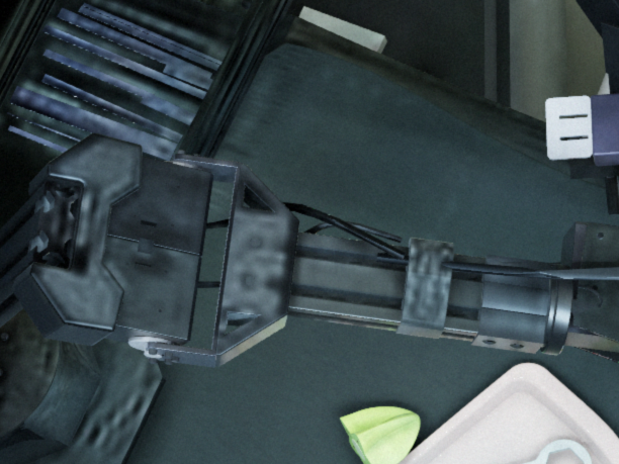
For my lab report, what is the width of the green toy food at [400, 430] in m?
0.05 m

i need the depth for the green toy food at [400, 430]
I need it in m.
1.30 m

